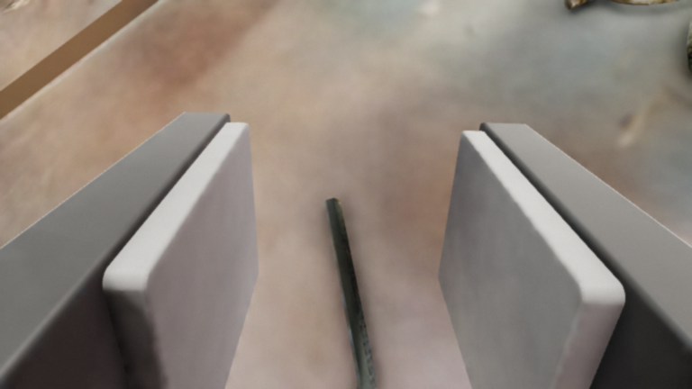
The spot at pixel 52,76 is located 10.0 in from the end effector's fingertips.
From the end effector fingertips to the spot at pixel 679,208 it is 5.6 in.
Relative to the end effector, the spot at pixel 478,14 falls on the right.
